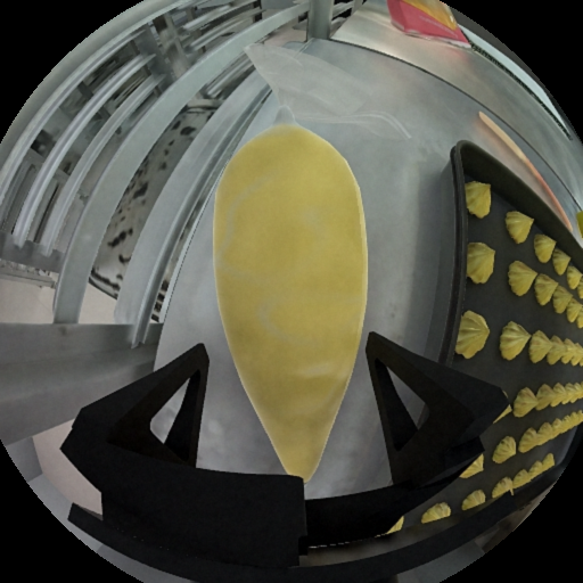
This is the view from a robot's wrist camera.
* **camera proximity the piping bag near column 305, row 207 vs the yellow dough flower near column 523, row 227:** The piping bag
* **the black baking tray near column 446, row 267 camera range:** 134 millimetres
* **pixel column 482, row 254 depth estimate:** 122 millimetres
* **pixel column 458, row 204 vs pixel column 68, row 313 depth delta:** 35 millimetres
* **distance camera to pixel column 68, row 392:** 69 millimetres
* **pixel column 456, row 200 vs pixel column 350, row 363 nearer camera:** Pixel column 350, row 363
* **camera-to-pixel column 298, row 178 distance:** 72 millimetres
